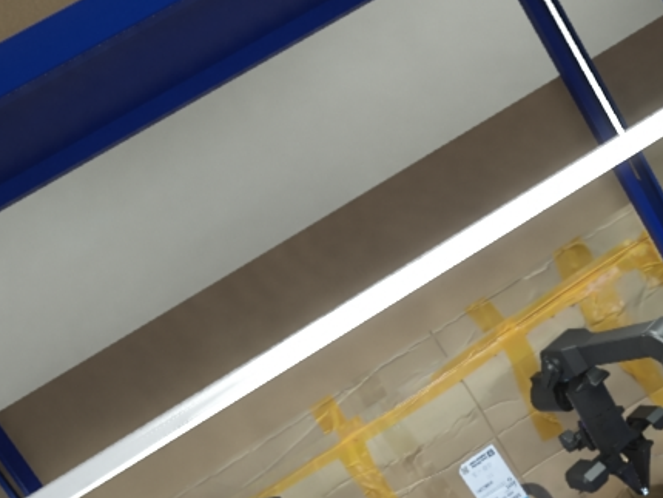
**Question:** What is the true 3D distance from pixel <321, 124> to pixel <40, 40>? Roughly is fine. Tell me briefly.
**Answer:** About 1.9m.

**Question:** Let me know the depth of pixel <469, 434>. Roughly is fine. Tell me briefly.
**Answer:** 1.3m.

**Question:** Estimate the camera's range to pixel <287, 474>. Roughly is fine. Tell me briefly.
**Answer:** The camera is 1.2m from pixel <287, 474>.

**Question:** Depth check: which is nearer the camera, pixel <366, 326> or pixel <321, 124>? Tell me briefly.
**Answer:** Pixel <366, 326> is closer.

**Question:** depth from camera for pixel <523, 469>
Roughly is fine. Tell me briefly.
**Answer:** Around 1.3m.

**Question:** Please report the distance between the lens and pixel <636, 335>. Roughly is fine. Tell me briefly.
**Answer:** Estimated at 0.9m.

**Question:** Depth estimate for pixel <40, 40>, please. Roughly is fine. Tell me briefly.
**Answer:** Close to 0.9m.

